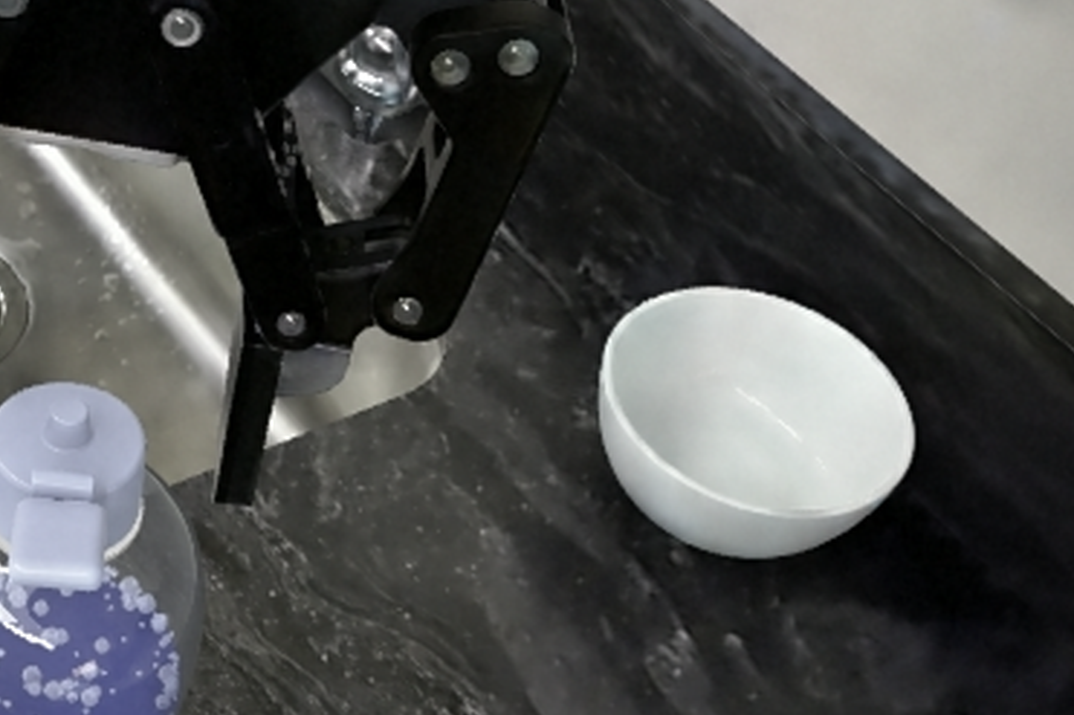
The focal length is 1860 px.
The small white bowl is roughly 117 mm across.
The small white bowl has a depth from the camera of 738 mm.
